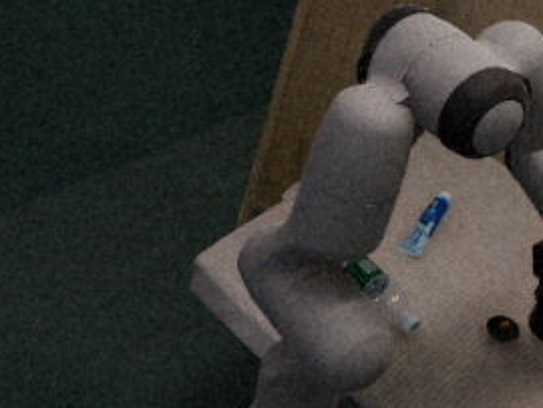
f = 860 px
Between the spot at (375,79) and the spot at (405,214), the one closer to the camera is the spot at (375,79).
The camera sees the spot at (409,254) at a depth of 1.67m.
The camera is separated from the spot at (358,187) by 0.91m.
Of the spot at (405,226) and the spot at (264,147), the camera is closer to the spot at (405,226).
